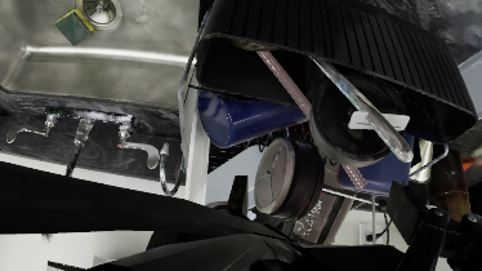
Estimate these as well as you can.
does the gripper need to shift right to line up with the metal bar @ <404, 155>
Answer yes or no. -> Yes
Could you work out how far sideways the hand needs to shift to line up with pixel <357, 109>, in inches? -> Right by 1.1 inches
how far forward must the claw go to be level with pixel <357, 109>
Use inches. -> ~1.1 inches
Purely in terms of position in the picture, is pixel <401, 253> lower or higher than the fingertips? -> Lower
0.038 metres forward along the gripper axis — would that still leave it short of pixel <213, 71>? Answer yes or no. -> Yes
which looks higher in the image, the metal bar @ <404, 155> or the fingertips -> The metal bar @ <404, 155>
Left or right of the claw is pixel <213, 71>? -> Left
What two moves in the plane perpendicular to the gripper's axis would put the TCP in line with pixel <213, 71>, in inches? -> Left by 3.1 inches; up by 2.5 inches
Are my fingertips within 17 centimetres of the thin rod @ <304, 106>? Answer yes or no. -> Yes
